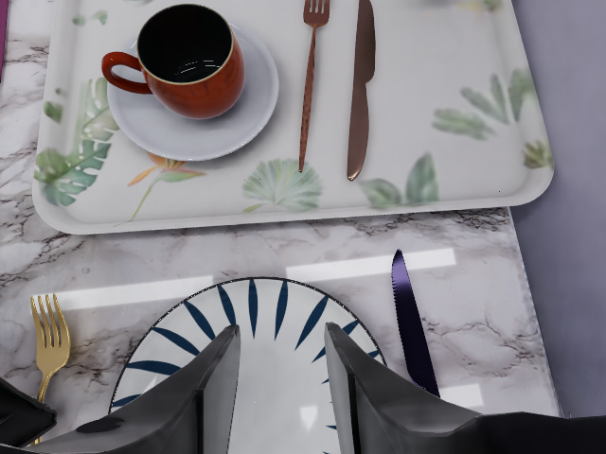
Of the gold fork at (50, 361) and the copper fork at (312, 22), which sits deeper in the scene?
The copper fork

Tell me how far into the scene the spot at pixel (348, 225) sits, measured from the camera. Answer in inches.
11.9 in

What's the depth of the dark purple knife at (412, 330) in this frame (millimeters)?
278 mm

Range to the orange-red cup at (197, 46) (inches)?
12.1 in

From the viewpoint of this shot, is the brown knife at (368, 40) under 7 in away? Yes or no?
No

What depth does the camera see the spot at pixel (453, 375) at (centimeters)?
27.3 cm

